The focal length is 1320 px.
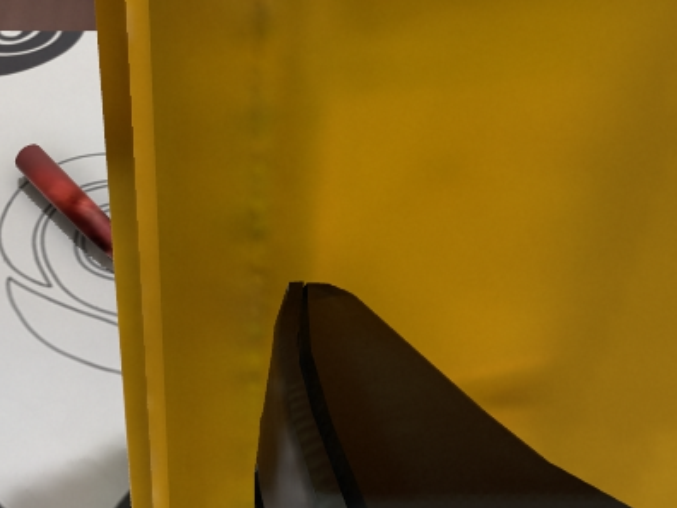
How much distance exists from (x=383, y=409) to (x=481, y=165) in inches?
1.06

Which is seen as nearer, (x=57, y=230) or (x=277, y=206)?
(x=277, y=206)

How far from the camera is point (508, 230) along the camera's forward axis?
0.086 metres

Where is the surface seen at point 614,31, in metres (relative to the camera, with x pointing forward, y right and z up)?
(0.075, 0.016, 0.013)

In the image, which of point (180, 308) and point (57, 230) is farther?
point (57, 230)

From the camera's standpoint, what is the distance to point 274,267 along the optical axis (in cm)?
8.7

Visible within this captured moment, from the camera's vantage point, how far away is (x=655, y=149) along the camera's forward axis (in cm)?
8.1

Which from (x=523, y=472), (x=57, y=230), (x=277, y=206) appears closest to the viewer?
(x=523, y=472)

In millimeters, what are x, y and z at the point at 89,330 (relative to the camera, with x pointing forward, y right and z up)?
(331, -63, -19)

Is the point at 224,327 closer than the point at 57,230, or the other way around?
the point at 224,327

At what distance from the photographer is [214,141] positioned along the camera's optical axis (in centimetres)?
7.9

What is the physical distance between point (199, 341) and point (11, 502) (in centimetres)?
21.8

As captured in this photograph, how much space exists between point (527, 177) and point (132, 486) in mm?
31

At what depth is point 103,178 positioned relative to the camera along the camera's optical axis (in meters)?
0.372

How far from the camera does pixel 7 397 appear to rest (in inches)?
12.42

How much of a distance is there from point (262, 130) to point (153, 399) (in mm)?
18

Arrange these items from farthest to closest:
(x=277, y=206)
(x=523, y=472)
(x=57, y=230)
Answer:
(x=57, y=230) > (x=277, y=206) > (x=523, y=472)

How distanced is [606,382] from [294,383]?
1.61 inches

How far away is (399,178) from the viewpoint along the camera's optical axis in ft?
0.269

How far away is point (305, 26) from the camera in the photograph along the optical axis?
74mm

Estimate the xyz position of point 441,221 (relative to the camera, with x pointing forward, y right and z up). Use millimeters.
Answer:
(85, 7, 2)

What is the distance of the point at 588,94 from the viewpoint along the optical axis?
0.256 ft

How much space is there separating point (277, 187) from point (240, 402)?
2.1cm
